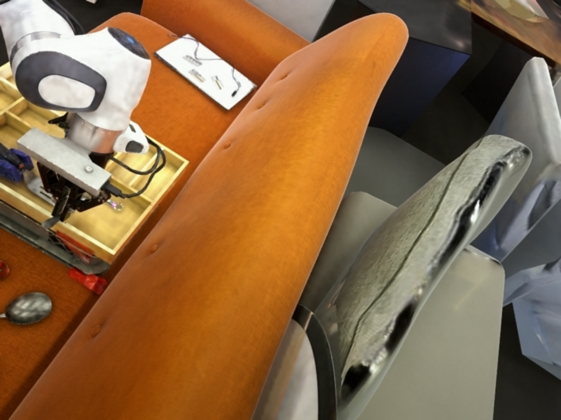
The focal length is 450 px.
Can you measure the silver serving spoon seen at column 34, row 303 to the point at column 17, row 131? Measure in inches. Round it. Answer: approx. 14 inches
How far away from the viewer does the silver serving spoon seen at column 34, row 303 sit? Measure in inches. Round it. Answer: approx. 35 inches
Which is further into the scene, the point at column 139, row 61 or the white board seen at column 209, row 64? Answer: the white board seen at column 209, row 64
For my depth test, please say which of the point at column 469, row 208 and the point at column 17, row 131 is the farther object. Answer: the point at column 17, row 131
